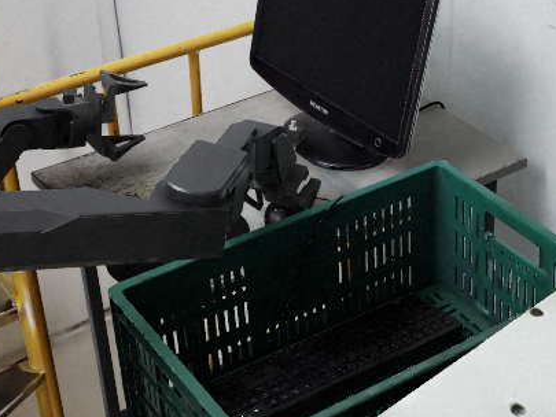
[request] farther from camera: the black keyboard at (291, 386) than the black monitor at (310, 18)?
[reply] No.
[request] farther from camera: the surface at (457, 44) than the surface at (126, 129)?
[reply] No.
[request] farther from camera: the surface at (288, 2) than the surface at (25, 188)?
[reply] No.
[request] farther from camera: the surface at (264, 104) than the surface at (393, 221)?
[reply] Yes.
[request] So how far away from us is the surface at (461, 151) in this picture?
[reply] It's 6.9 feet away.
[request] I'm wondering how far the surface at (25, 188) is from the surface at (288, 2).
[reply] Somewhere around 5.7 feet.
